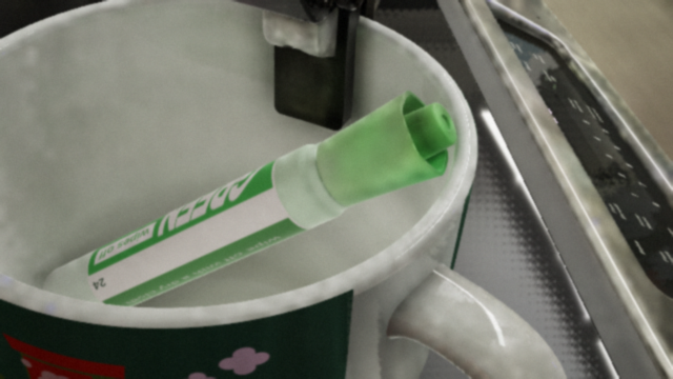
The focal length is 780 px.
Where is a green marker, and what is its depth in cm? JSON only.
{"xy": [266, 222], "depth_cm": 17.5}
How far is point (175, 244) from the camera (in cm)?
18.6
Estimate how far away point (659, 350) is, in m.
0.275
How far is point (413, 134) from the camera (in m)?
0.159
